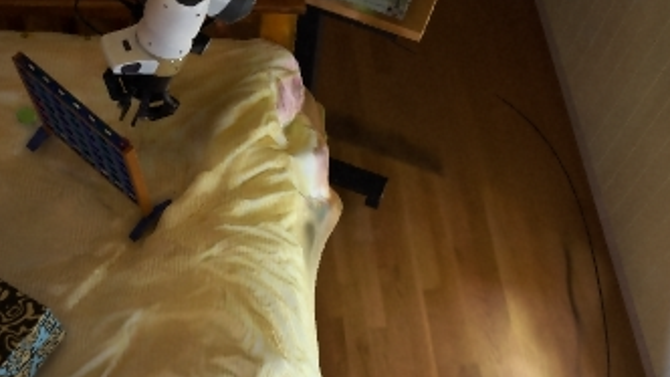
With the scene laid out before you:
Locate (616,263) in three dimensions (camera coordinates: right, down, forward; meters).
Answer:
(0.808, 0.214, 2.532)

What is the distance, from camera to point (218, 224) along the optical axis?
1523mm

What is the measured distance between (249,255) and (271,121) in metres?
0.290

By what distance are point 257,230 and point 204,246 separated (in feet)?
0.354

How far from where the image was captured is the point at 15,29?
1.757 m

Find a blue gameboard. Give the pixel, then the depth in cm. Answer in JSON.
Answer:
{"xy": [79, 123], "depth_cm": 141.9}

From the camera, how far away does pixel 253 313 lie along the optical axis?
1475mm

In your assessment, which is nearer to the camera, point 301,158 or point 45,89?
point 45,89

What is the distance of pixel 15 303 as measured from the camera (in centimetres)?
135.5

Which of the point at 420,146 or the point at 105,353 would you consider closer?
the point at 105,353

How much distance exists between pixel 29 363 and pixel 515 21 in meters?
2.151

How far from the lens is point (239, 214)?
156.0cm

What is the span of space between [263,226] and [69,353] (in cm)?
38.1

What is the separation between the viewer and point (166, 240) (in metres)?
1.507

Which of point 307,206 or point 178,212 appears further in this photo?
point 307,206

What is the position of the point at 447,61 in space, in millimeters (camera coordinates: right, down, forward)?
(365, -414, 2903)

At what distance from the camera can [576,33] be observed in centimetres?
277.1

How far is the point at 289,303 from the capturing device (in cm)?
154.9
